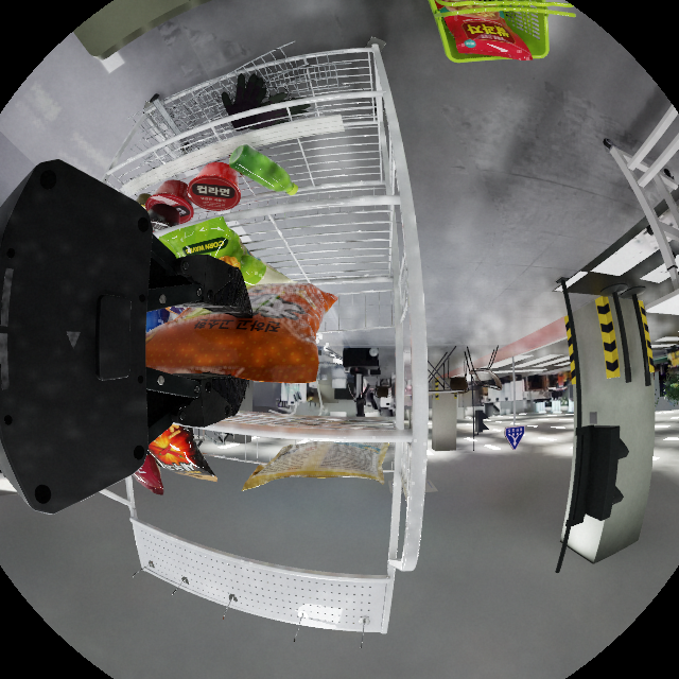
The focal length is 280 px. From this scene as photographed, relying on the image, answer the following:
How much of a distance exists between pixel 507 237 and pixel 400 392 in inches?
52.36

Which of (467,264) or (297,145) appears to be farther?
(467,264)

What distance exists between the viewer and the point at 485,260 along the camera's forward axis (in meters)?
1.58

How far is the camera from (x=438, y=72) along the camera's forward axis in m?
0.51

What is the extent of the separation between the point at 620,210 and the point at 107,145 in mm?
2371

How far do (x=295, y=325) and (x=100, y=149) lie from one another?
1271mm

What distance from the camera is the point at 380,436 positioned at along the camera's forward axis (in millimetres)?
251

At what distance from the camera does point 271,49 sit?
0.45m

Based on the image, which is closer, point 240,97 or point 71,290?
point 71,290

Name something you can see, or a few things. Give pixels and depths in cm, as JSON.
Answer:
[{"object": "snack rack", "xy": [310, 432], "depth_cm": 26.1}, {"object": "red container", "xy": [220, 183], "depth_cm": 50.2}, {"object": "green basket", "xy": [453, 51], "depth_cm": 35.5}]

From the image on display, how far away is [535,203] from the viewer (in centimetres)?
98.8

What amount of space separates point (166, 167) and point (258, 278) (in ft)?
1.38

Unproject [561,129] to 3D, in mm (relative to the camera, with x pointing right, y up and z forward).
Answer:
(785, 740, 567)

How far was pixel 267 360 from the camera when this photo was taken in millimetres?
167

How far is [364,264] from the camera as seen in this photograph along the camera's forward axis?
1760 millimetres

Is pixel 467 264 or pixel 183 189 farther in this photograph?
pixel 467 264

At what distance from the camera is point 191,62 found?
437mm

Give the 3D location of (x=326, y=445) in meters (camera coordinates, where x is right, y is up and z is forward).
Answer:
(-0.018, -0.143, 0.362)
